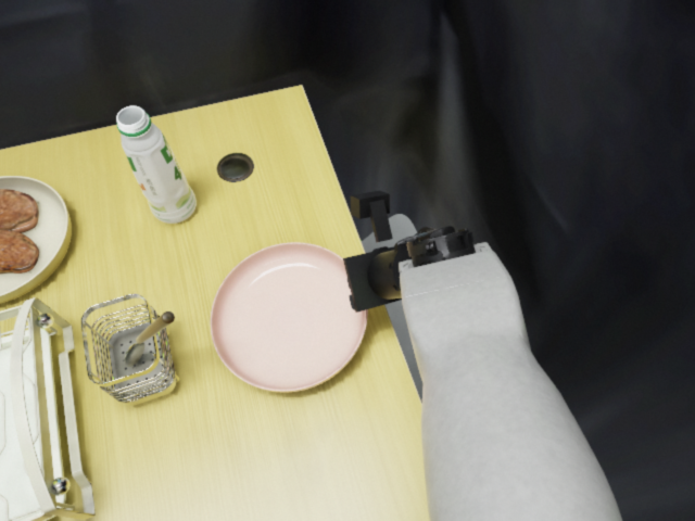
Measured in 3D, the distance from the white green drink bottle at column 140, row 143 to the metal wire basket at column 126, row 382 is 30.3 centimetres.
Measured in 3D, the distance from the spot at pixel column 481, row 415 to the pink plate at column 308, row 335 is 43.3 centimetres.
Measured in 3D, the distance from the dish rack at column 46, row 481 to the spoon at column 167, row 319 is 21.5 centimetres.
